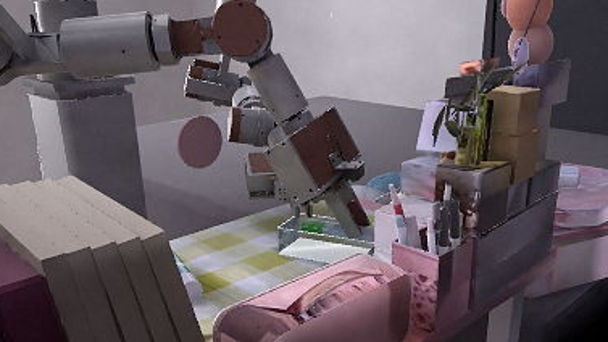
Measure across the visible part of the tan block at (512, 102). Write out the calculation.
Physical size ≈ 6.0 cm
Edge pixels: (512, 85), (512, 135)
Size in pixels = 135 − 85 = 50 px
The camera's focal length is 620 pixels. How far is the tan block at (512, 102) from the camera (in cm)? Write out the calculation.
Distance = focal length × physical size ÷ size in pixels = 620 × 6.0 ÷ 50 = 74.4 cm
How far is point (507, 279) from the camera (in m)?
0.795
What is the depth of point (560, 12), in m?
2.420
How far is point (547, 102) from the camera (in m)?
0.777
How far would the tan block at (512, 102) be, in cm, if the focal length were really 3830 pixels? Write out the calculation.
Distance = focal length × physical size ÷ size in pixels = 3830 × 6.0 ÷ 50 = 459.6 cm
